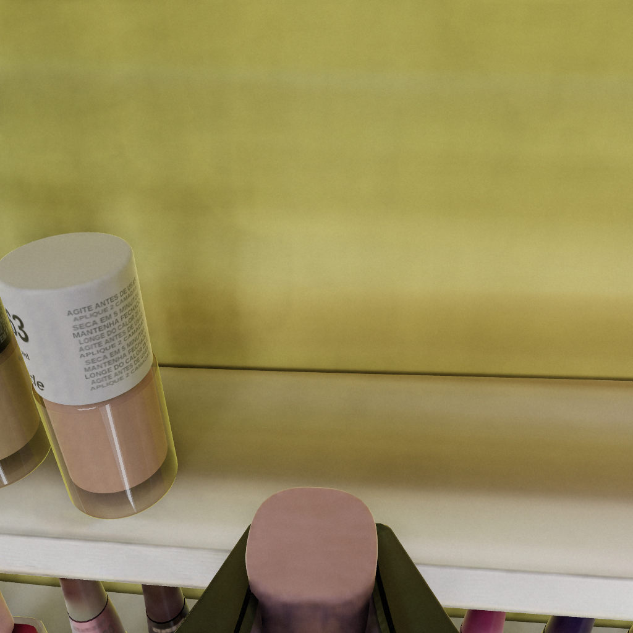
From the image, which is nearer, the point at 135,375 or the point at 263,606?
the point at 263,606

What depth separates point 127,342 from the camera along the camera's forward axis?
124 mm

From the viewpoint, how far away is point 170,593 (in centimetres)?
19.2

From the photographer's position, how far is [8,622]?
22.1cm

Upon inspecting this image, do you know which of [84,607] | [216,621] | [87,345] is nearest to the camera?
[216,621]

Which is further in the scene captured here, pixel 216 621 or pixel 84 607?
pixel 84 607

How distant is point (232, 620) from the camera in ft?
0.223

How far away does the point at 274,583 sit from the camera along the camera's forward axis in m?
0.071

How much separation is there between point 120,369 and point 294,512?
62 millimetres

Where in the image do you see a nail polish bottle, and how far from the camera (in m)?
(313, 582), 0.071 m

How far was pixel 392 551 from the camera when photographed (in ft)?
0.286

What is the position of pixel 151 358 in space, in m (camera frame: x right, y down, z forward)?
(-0.039, 0.010, 0.136)

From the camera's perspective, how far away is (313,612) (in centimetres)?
7.1

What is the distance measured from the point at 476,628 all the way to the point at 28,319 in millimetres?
162

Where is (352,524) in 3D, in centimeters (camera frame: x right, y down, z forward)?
(0.5, 2.8, 7.8)

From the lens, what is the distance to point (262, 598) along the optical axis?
72 mm

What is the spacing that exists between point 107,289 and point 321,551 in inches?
2.71

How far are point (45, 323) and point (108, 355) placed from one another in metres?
0.014
